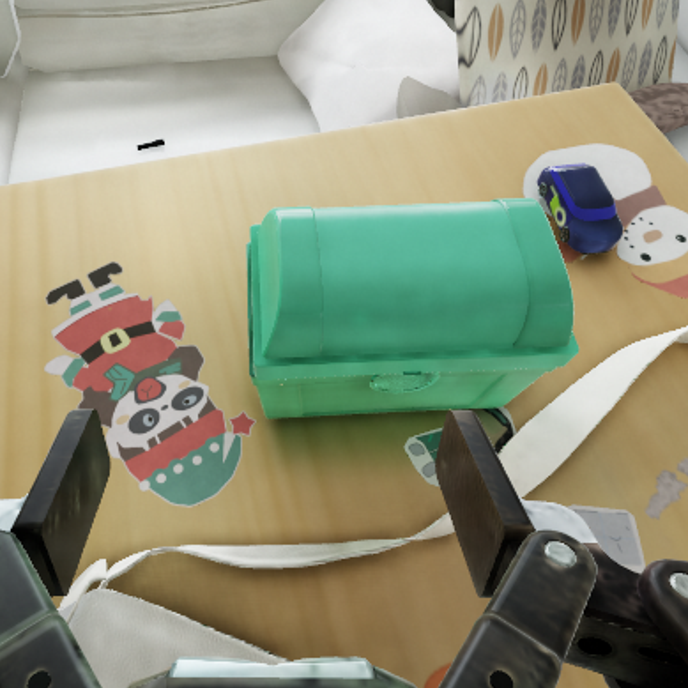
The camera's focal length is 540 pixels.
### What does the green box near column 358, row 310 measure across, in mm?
129 mm

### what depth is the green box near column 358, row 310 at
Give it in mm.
206 mm

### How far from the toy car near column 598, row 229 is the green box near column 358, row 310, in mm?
213 mm

